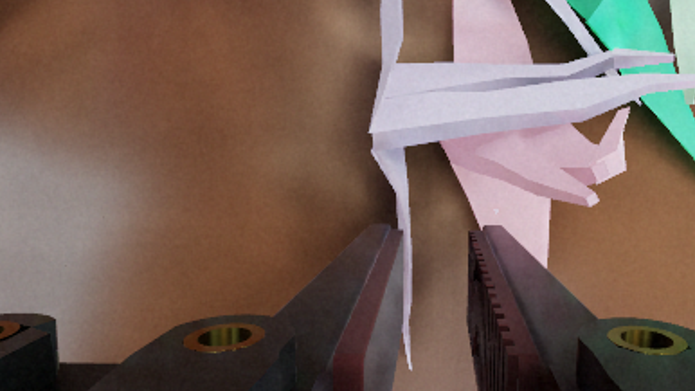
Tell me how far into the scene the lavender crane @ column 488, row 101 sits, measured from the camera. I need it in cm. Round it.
11 cm.
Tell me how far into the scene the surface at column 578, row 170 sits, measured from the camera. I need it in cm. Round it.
8 cm.
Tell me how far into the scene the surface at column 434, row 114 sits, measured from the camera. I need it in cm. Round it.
11 cm.
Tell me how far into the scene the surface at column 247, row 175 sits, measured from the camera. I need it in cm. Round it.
14 cm.
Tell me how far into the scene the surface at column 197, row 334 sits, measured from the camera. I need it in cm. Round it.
5 cm.
